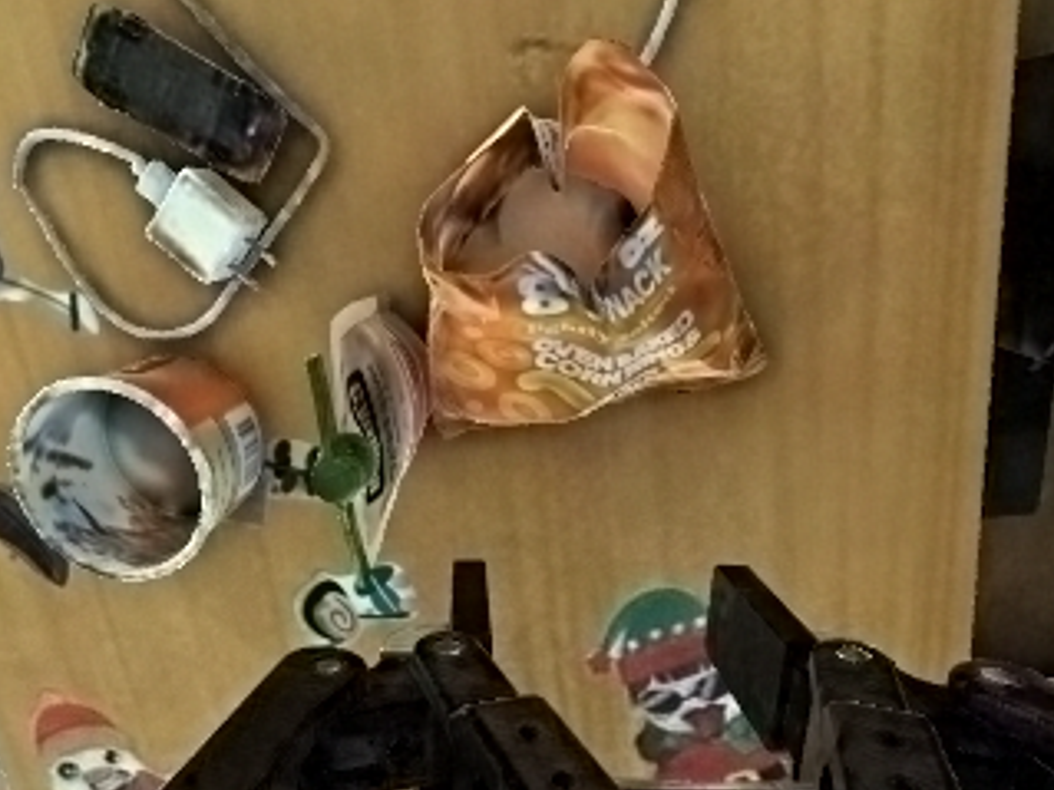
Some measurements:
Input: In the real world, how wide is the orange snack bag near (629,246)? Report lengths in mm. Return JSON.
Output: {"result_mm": 86}
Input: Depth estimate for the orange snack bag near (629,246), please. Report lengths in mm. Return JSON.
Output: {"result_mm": 211}
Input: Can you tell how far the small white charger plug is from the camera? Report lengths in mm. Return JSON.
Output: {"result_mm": 286}
